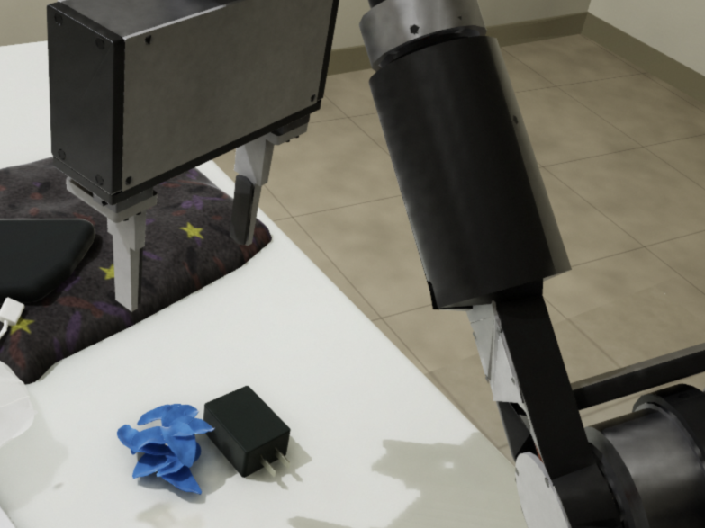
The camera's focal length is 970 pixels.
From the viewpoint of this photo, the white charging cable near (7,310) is 698 mm away.
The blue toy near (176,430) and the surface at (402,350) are 1371 mm apart.
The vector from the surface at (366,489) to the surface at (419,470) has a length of 44 mm.
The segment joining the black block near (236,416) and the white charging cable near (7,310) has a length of 189 mm.
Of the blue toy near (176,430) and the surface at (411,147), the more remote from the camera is the blue toy near (176,430).
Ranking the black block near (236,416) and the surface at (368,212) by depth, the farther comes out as the surface at (368,212).
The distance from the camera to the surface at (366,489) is 661 mm.
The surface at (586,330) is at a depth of 2138 mm.
